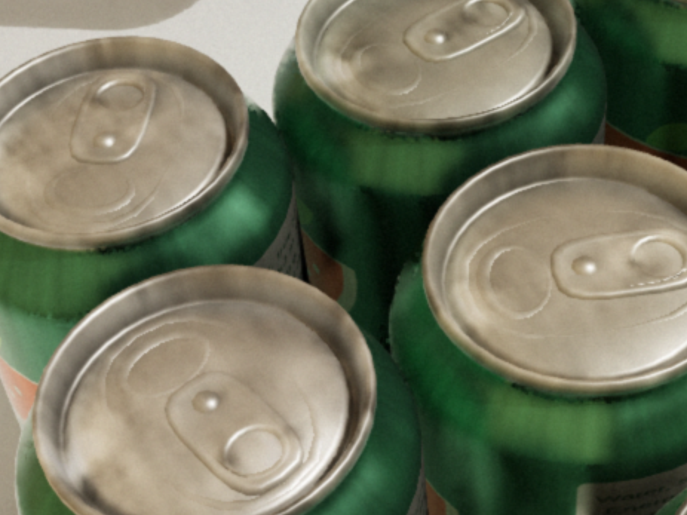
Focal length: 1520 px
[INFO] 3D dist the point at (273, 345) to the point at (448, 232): 3.7 cm
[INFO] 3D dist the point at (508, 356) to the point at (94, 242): 7.4 cm
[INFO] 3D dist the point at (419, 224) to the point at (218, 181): 4.0 cm
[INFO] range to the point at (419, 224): 28.5 cm
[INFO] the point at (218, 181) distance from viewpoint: 26.9 cm
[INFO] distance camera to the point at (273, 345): 24.7 cm
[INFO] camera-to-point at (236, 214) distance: 27.4 cm
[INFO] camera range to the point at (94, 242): 26.3 cm
